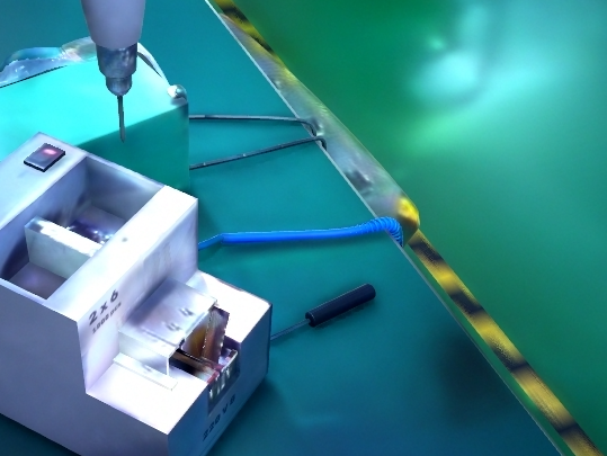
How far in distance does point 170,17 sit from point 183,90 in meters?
0.278

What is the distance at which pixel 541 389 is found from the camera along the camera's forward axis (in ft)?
5.751

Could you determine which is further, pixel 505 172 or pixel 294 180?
pixel 505 172

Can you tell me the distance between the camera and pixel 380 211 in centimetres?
173.3

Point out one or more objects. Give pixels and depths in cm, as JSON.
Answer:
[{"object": "blue cord", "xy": [392, 223], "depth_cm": 87.1}, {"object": "white boxy machine", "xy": [79, 297], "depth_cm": 59.8}, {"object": "black hand screwdriver", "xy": [360, 293], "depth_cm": 79.5}]

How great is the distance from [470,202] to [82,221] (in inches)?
58.03

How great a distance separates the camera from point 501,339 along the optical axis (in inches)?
72.03

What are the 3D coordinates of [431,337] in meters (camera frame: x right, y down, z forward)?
(0.097, 0.083, 0.784)

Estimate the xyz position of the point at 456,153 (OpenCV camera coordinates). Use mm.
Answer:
(327, -159, 2210)

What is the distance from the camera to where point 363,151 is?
184.9 cm

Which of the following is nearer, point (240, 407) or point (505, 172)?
point (240, 407)

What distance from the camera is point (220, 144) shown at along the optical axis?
0.937 metres

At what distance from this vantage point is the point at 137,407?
2.045ft

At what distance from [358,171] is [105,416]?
47.49 inches

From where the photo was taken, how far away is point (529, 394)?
5.717ft

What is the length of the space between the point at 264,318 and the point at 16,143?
0.239 meters

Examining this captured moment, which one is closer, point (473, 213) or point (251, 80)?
point (251, 80)

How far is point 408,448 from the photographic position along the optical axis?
709 millimetres
